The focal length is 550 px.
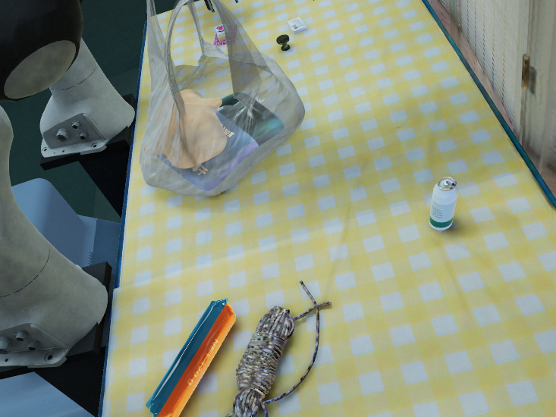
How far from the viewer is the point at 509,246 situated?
0.774 metres

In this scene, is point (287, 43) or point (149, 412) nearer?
point (149, 412)

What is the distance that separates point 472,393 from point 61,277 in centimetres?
58.4

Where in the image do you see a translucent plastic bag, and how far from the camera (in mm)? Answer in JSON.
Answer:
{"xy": [225, 140], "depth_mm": 934}

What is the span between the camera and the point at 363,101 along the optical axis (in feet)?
3.510

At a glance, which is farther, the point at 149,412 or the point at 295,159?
the point at 295,159

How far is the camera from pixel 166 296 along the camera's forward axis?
2.907 feet

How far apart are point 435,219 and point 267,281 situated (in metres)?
0.269

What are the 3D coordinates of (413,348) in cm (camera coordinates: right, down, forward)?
(17.5, 18.1, 71.6)

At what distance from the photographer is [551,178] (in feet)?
3.040

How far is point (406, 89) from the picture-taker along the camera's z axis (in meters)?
1.059

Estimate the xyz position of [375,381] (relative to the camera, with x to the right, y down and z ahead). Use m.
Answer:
(0.124, 0.220, 0.700)

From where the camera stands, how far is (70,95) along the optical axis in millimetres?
1121

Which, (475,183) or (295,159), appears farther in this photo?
(295,159)

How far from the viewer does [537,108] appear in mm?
837

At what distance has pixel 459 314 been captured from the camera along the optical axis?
2.391ft

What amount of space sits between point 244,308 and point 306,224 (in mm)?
175

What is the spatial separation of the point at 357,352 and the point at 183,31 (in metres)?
1.048
